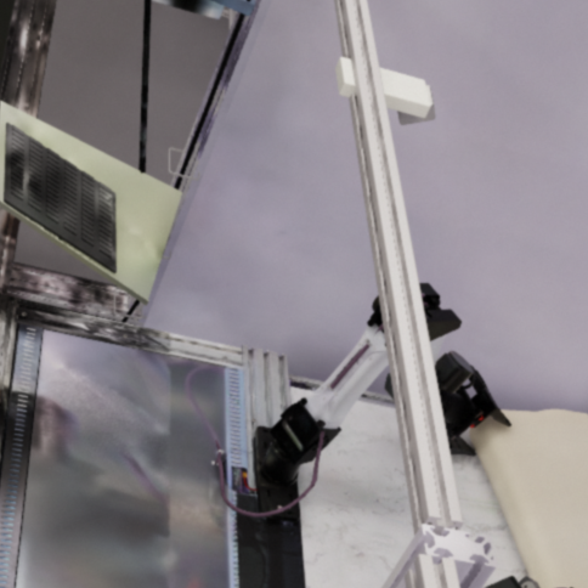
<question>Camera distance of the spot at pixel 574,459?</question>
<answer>2.69 meters</answer>
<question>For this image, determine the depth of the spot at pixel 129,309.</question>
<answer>2.68 meters</answer>
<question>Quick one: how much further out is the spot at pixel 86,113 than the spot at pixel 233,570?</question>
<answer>0.77 meters</answer>
